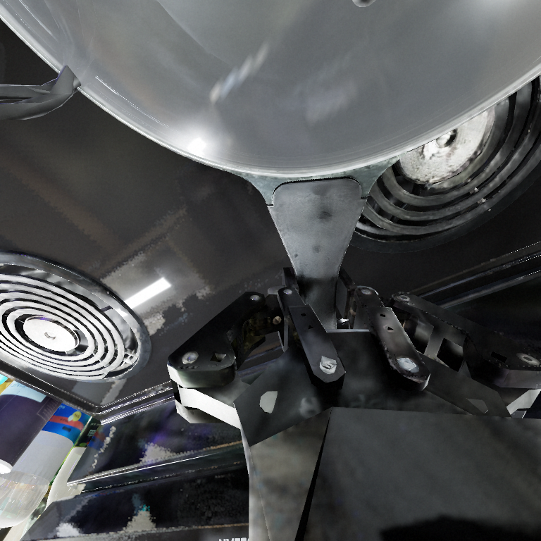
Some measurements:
What is the distance between the camera and the surface at 64,132? Tell me briefly. Approximately 16.7 cm.
distance from camera to the surface at 215,241? Tell me briefly. Approximately 21.3 cm.
How far back from the lens is the surface at 242,220? Tell me briefly. Roughly 20.0 cm from the viewpoint.
Can you tell how far the surface at 82,108 is from the camera? Tell me briefly. Depth: 15.8 cm.
